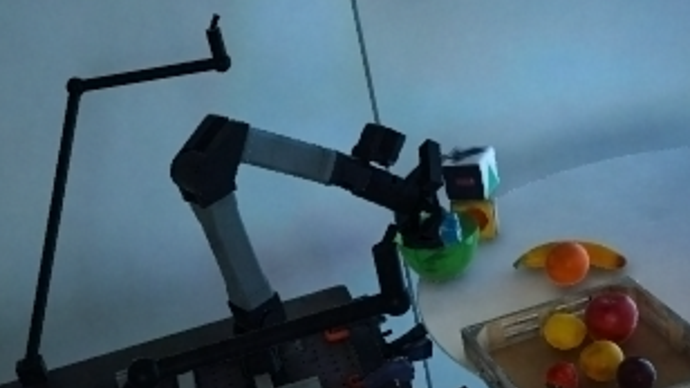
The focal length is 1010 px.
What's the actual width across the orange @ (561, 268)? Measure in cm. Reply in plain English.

7 centimetres

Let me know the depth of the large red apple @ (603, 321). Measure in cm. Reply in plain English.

It's roughly 149 centimetres from the lens.

